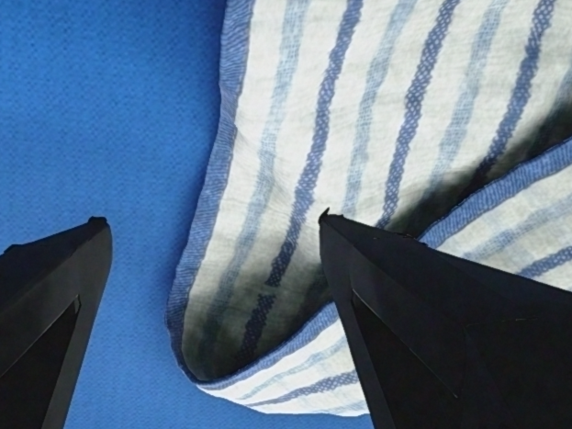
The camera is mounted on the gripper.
Checking: how far is the surface at (342, 318) from the surface at (7, 347)? Measure in inches. The real-world distance between the surface at (342, 318) and the surface at (7, 347) is approximately 3 in.
What's the straight distance from the surface at (184, 240) over to the surface at (82, 262)? Measure in inches. Going straight from the surface at (184, 240) to the surface at (82, 262) covers 3 in.
Guess how far the surface at (7, 347) is from the lens. Measure in inches. The surface at (7, 347) has a depth from the camera of 4 in.
From where the camera is, is the surface at (557, 4) the more distant one compared to the surface at (82, 262)? Yes
the camera and the surface at (291, 73) less than 4 in apart? No
I'd like to know the distance between the surface at (557, 4) and the surface at (176, 218). Measure in inches. The real-world distance between the surface at (557, 4) and the surface at (176, 218) is approximately 5 in.
Find which of the surface at (342, 318) and the surface at (176, 218) lies farther from the camera. Checking the surface at (342, 318) against the surface at (176, 218), the farther from the camera turns out to be the surface at (176, 218).
